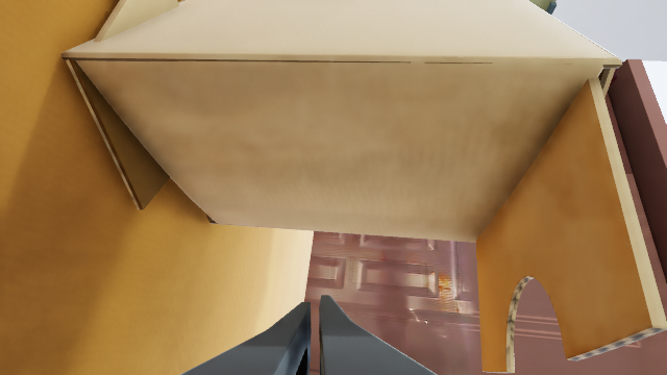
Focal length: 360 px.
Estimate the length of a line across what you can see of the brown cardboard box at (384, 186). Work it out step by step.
Real span: about 14.3 cm
Edges: (126, 186), (628, 186)
Span in the image = 628 - 126 = 502 px
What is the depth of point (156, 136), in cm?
12.2
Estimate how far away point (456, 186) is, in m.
0.129
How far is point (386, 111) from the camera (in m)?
0.101
